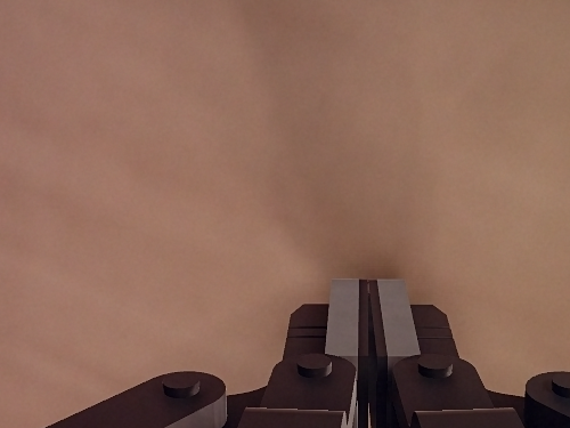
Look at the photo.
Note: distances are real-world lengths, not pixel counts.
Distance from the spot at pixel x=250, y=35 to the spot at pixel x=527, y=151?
Roughly 54 mm.
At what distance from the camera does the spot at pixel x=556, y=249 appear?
Roughly 167 mm.
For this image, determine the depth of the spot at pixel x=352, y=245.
Roughly 184 mm.
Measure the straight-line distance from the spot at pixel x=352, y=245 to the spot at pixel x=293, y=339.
Roughly 29 mm.
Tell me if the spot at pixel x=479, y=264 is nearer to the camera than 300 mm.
Yes.
